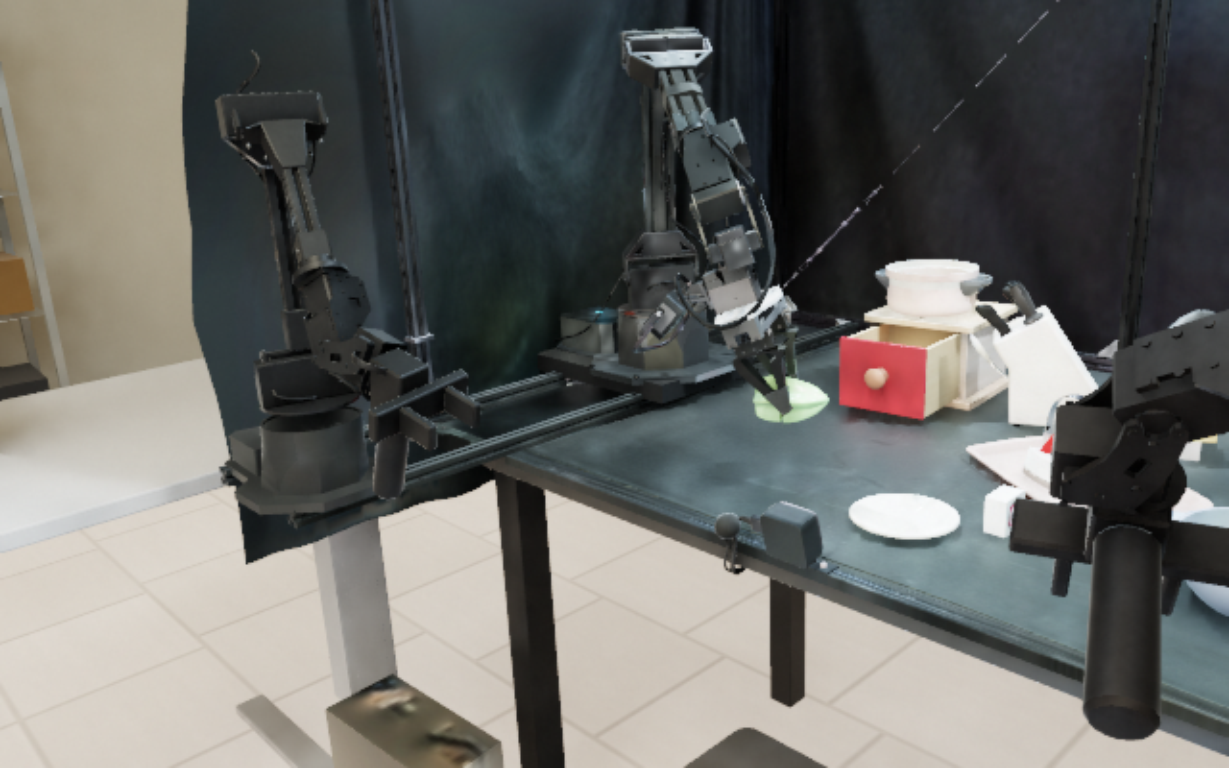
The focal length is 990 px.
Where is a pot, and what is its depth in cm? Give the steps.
Position in the image: (938, 285)
Endpoints: (887, 288), (982, 288)
Apparent size = 982 - 887 = 95 px
Real size ≈ 11.7 cm
Distance = focal length × real size / apparent size = 990 × 11.7 / 95 = 121.9 cm
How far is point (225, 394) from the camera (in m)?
1.181
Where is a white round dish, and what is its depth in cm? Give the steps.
Position in the image: (899, 515)
Endpoints: (848, 516), (958, 516)
Apparent size = 958 - 848 = 110 px
Real size ≈ 10.1 cm
Distance = focal length × real size / apparent size = 990 × 10.1 / 110 = 90.9 cm
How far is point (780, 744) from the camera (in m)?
1.819
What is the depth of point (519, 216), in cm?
139.4
